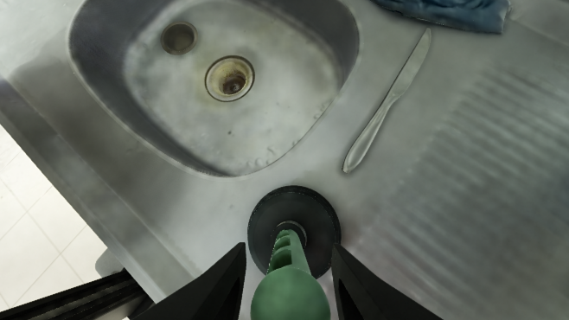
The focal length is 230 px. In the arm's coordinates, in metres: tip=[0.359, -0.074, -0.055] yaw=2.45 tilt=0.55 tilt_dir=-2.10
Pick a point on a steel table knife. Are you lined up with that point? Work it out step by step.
Steel table knife: pixel (367, 138)
Spot straight below the gripper: (292, 246)
Gap right in the picture: about 0.073 m
Gap up in the picture: about 0.094 m
Picture right, in the arm's axes = (cos(yaw), sin(yaw)) = (cos(2.45), sin(2.45)) = (-0.770, 0.638)
Picture up, in the arm's axes = (-sin(yaw), cos(yaw)) = (-0.638, -0.770)
Move = gap right * picture right + gap up * picture up = 0.073 * (-0.770, 0.638) + 0.094 * (-0.638, -0.770) = (-0.116, -0.026) m
New position = tip + move = (0.359, -0.074) + (-0.116, -0.026) = (0.243, -0.100) m
Length of the move = sqrt((-0.116)^2 + (-0.026)^2) = 0.119 m
Lined up (within 0.02 m)? 0.119 >= 0.02, so no
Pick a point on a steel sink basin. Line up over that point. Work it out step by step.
Steel sink basin: pixel (196, 109)
Spot straight below the gripper: (292, 246)
Gap right in the picture: about -0.184 m
Gap up in the picture: about 0.185 m
Picture right, in the arm's axes = (cos(yaw), sin(yaw)) = (cos(2.45), sin(2.45)) = (-0.770, 0.638)
Picture up, in the arm's axes = (-sin(yaw), cos(yaw)) = (-0.638, -0.770)
Move = gap right * picture right + gap up * picture up = -0.184 * (-0.770, 0.638) + 0.185 * (-0.638, -0.770) = (0.024, -0.260) m
New position = tip + move = (0.359, -0.074) + (0.024, -0.260) = (0.383, -0.334) m
Length of the move = sqrt(0.024^2 + (-0.260)^2) = 0.261 m
Already lined up (within 0.02 m)? 0.261 >= 0.02, so no
